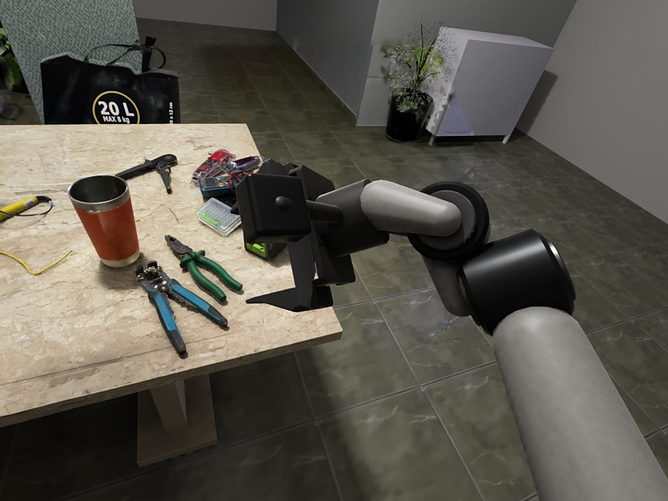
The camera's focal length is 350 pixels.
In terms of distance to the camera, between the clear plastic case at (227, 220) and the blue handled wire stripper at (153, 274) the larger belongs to the clear plastic case.
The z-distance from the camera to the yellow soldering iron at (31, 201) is 75 cm.
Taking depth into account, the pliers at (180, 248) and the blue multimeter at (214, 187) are 21 cm apart.
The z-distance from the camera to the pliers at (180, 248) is 71 cm.
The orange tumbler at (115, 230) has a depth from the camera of 61 cm.
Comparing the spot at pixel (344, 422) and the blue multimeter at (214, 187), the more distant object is the spot at pixel (344, 422).
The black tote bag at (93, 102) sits 129 cm from the camera.
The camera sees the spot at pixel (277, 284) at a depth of 71 cm.
